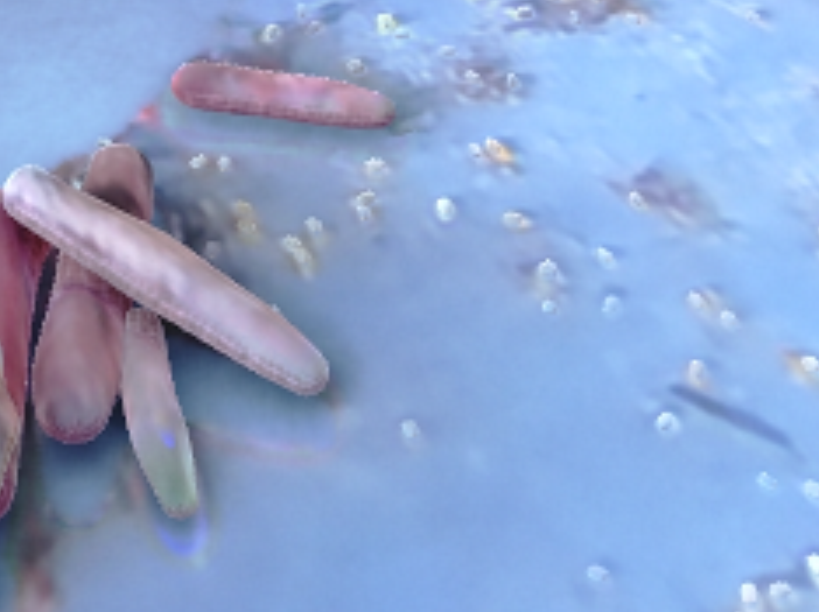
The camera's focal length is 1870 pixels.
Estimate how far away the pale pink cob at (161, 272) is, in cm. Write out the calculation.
Real span: about 16.9 cm
Opposite edges: (7, 180), (328, 373)
Span in the image = sqrt((328 - 7)^2 + (373 - 180)^2) = 375 px
Distance from the camera = focal length * real span / span in the image = 1870 * 16.9 / 375 = 84.3 cm
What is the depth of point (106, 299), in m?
0.845
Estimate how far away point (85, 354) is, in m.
0.823
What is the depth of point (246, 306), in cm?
84.6
